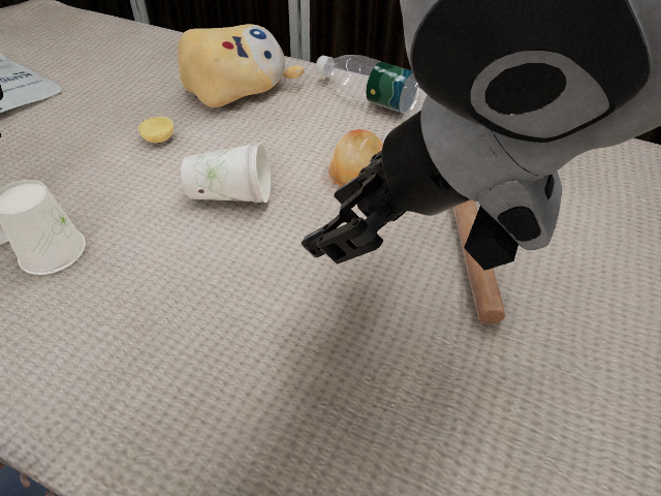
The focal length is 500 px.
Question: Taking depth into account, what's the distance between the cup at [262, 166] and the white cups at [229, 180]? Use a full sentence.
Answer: The distance from the cup at [262, 166] to the white cups at [229, 180] is 69 mm.

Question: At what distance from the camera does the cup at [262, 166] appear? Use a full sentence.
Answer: The camera is separated from the cup at [262, 166] by 628 mm.

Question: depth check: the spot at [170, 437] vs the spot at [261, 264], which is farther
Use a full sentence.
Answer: Of the spot at [170, 437] and the spot at [261, 264], the one with the larger depth is the spot at [261, 264].

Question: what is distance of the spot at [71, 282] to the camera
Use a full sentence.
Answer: The range from the camera to the spot at [71, 282] is 530 mm.

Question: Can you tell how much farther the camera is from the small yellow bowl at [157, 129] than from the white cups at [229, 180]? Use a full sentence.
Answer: The front-to-back separation from the white cups at [229, 180] back to the small yellow bowl at [157, 129] is 144 mm.

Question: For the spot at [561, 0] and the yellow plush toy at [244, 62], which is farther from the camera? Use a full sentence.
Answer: Depth comparison of the spot at [561, 0] and the yellow plush toy at [244, 62]: the farther is the yellow plush toy at [244, 62].

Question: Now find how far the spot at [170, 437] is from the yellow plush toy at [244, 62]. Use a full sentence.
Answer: The direct distance between the yellow plush toy at [244, 62] and the spot at [170, 437] works out to 523 mm.

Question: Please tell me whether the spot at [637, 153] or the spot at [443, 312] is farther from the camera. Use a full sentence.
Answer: Ranking the spot at [637, 153] and the spot at [443, 312] by depth, the farther comes out as the spot at [637, 153].

